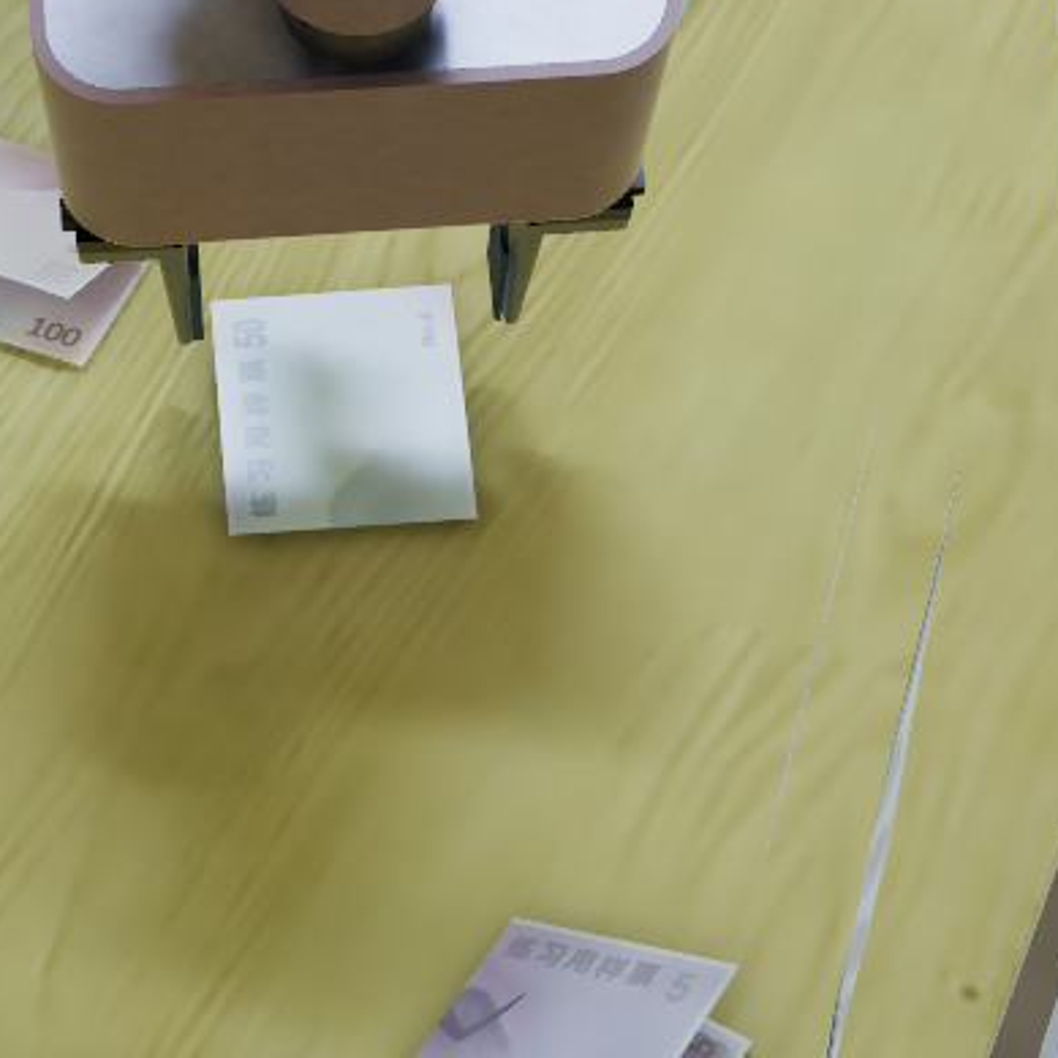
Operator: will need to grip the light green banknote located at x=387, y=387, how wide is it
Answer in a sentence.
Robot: I'd put it at 68 mm.
